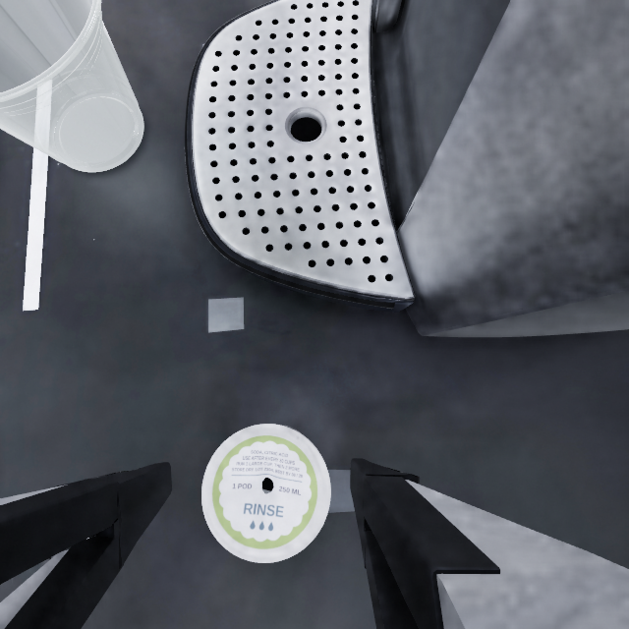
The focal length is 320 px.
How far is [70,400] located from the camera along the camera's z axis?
173 mm

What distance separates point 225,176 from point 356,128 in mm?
70

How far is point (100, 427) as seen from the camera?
0.171 meters

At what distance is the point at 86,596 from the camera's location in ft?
0.243

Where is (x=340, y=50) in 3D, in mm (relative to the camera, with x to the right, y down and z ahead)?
(14, -140, 171)

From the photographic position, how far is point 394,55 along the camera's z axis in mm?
174

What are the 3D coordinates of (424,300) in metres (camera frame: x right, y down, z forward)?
(0.050, -0.006, 0.147)

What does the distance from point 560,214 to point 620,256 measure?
12 millimetres

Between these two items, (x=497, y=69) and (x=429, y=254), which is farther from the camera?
(x=429, y=254)

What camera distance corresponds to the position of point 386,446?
0.556ft

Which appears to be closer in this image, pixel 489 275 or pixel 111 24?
pixel 489 275

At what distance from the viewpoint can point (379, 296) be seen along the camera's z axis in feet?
0.497

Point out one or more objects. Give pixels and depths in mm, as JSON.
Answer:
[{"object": "perforated tray", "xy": [296, 267], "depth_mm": 151}, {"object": "white coffee capsule", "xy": [254, 523], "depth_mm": 125}]

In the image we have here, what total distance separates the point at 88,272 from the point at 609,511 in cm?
30.6

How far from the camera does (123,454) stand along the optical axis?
0.168 metres

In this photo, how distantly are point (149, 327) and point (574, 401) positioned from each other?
9.22 inches

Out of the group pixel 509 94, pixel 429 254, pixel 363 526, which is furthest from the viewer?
pixel 429 254

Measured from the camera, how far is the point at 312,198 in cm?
15.7
